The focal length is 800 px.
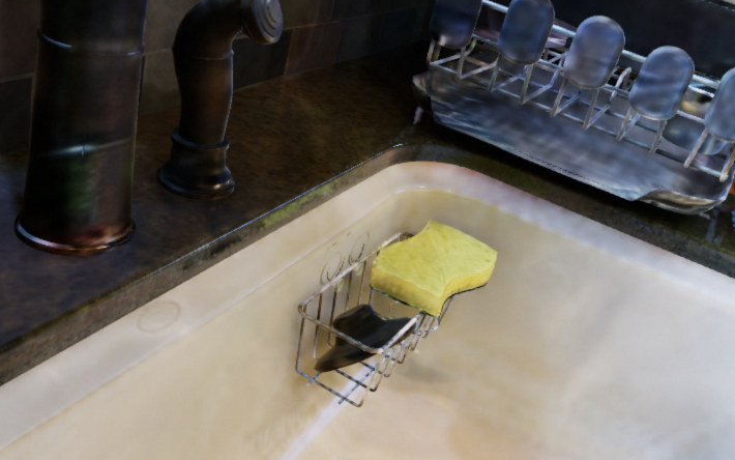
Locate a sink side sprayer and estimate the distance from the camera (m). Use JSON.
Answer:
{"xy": [225, 8], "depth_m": 0.455}

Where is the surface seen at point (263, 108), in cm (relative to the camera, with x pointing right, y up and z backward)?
(-8.6, 10.1, -67.1)

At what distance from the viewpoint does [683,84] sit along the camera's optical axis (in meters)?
0.612

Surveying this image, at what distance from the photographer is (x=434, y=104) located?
0.745m

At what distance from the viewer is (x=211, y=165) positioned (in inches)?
19.70

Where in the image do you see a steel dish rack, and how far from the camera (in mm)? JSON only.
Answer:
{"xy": [604, 120], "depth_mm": 839}

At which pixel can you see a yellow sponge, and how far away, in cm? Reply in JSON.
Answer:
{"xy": [445, 265], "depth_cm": 61.9}

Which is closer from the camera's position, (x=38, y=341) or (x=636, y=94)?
(x=38, y=341)

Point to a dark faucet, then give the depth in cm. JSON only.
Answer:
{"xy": [85, 137], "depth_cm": 39.2}

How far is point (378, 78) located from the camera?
83.2 cm

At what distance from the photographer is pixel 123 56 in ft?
1.251

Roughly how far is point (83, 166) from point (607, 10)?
719 mm

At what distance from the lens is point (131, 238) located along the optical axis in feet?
1.449

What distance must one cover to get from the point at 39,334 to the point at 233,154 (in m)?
0.240

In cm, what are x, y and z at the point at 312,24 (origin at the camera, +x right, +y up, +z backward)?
(-5.2, 19.5, -76.3)

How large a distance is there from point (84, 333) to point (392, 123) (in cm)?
39.0

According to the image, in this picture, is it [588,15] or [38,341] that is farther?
[588,15]

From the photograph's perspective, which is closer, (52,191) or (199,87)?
(52,191)

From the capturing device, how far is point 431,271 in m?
0.604

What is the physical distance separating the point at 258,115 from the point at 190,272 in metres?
0.231

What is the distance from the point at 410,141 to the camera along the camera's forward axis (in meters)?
0.687
